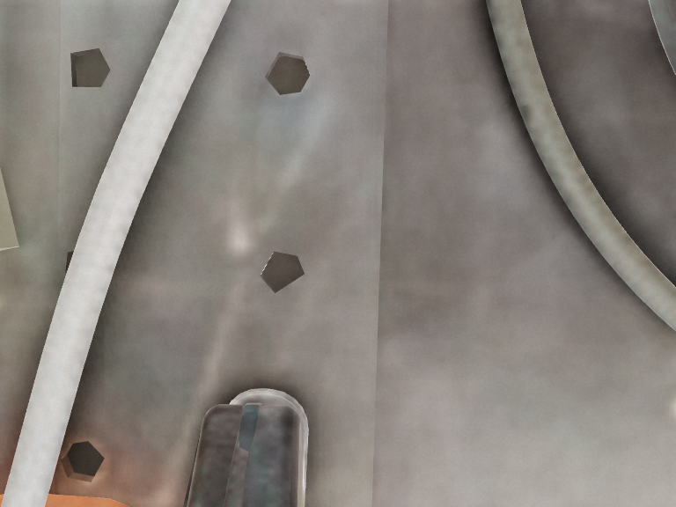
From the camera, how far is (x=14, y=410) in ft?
0.339

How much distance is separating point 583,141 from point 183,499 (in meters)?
0.074

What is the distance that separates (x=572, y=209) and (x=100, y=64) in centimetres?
6.6

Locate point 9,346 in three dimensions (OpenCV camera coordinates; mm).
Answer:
(-42, 12, 103)

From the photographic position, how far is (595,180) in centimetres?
11.4

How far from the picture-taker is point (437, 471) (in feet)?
0.382

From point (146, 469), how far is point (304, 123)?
0.049 m

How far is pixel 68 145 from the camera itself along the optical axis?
102 mm

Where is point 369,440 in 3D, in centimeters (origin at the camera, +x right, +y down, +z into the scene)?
(0.4, 2.4, 10.4)

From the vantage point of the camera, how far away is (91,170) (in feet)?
0.335

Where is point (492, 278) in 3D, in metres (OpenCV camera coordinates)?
(0.022, 0.004, 0.115)

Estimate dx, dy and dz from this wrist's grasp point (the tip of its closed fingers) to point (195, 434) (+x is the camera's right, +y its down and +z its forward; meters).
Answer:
(-0.009, -0.001, 0.009)

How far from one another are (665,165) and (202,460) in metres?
0.077

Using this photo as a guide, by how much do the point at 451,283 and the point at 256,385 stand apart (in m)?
0.032

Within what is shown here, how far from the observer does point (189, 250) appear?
102 mm

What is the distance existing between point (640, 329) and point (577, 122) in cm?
3.1

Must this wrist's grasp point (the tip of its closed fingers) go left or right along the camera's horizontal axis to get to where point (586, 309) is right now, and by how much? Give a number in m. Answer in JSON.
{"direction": "right", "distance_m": 0.045}

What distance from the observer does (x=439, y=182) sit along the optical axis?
114 mm

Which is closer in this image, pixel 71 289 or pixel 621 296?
pixel 71 289

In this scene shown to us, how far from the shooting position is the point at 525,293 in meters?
0.115

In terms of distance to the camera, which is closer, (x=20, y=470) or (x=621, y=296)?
(x=20, y=470)

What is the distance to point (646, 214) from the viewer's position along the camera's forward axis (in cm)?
11.5

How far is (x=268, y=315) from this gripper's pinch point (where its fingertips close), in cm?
1.8

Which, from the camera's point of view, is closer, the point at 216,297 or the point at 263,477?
the point at 263,477
